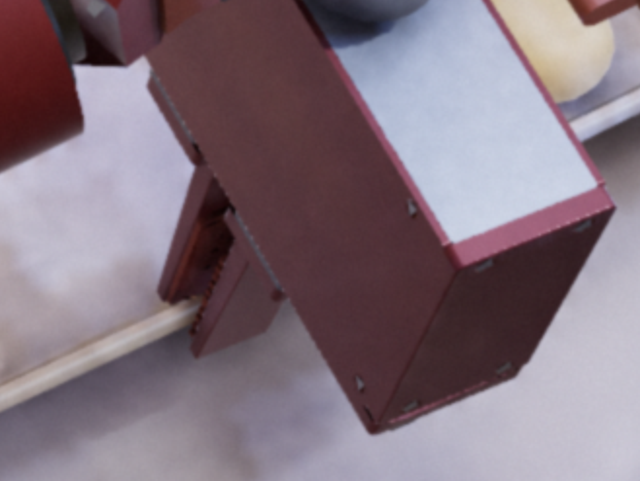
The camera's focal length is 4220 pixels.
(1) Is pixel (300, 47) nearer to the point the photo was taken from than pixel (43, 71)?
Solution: no
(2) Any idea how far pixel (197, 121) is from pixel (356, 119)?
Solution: 8.4 cm
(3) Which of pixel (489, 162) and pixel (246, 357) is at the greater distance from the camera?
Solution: pixel (246, 357)
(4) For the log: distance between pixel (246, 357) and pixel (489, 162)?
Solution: 20.7 cm
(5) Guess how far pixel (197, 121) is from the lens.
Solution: 102.6 cm
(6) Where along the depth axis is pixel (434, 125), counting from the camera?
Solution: 94.9 cm
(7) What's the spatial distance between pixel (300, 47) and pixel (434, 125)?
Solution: 3.8 cm
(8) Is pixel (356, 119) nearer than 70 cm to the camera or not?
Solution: no
